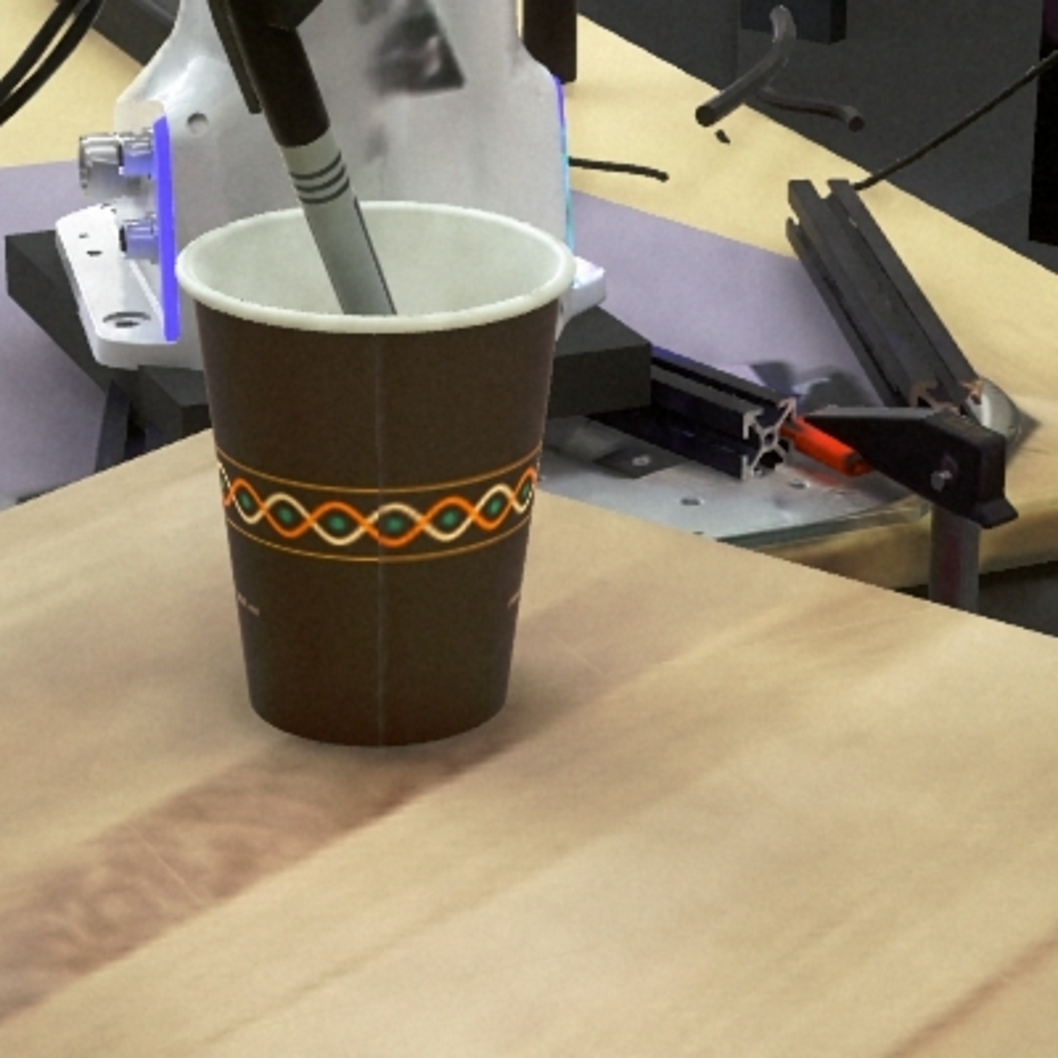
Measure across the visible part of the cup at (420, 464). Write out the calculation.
True size: about 7.3 cm
Opposite edges: (222, 499), (541, 443)
Apparent size = sqrt((541 - 222)^2 + (499 - 443)^2) = 324 px
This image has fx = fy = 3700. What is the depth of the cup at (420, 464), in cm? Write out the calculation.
Depth = focal length * true size / apparent size = 3700 * 7.3 / 324 = 83.4 cm
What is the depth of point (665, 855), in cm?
79.2
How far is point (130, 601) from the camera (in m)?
0.920
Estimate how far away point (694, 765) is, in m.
0.834
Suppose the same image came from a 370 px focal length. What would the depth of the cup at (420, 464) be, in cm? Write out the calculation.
Depth = focal length * true size / apparent size = 370 * 7.3 / 324 = 8.3 cm
